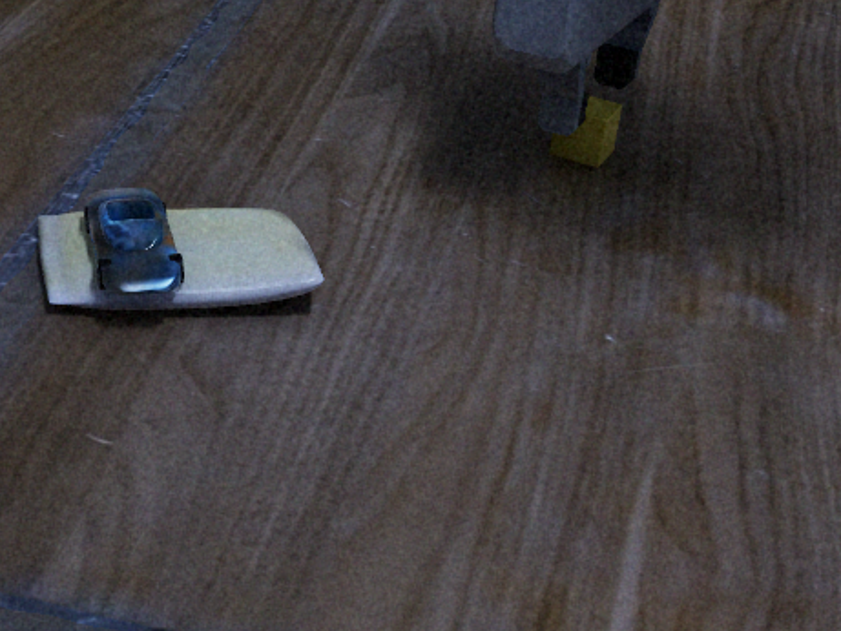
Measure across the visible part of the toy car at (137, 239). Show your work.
Real span ≈ 3.1 cm
Opposite edges: (93, 250), (171, 232)
Span in the image = sqrt((171 - 93)^2 + (250 - 232)^2) = 80 px
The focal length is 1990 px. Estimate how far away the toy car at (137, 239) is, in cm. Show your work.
Distance = focal length * real span / span in the image = 1990 * 3.1 / 80 = 77.1 cm
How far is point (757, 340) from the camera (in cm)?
79.5
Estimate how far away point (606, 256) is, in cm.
84.7
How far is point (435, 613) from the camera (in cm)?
60.4
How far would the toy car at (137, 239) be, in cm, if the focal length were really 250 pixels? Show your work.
Distance = focal length * real span / span in the image = 250 * 3.1 / 80 = 9.7 cm
